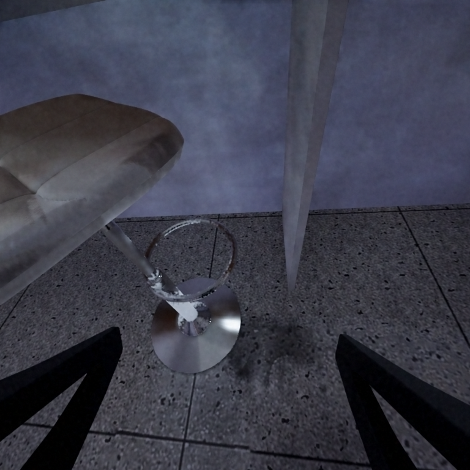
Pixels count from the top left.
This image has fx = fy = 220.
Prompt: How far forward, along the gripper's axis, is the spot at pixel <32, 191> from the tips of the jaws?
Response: 210 millimeters from the fingertips.

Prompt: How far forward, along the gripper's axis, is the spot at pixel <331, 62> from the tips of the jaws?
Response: 295 millimeters from the fingertips.

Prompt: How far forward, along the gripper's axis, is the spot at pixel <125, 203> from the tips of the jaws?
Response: 179 millimeters from the fingertips.

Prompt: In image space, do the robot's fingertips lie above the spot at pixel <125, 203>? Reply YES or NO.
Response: NO.

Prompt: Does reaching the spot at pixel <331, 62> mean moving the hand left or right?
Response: I'm going with right.

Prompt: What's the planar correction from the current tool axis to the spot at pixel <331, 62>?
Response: Go 134 millimeters right and 210 millimeters up.

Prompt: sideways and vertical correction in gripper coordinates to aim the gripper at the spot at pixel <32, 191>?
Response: Go 270 millimeters left and 40 millimeters up.

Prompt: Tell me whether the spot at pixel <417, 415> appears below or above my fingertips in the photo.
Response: The spot at pixel <417, 415> appears below the fingertips in the photo.

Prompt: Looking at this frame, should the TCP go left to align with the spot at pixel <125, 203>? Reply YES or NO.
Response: YES

